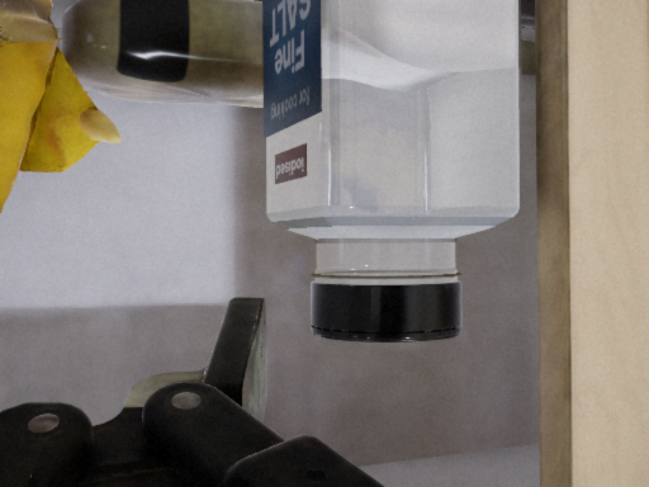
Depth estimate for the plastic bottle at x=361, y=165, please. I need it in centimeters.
24.5 cm

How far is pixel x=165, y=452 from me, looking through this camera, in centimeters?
10.4 cm

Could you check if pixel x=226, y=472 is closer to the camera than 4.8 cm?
No

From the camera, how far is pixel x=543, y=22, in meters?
0.279 m

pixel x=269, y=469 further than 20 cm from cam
No

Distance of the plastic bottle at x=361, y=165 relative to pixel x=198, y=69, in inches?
7.3 in

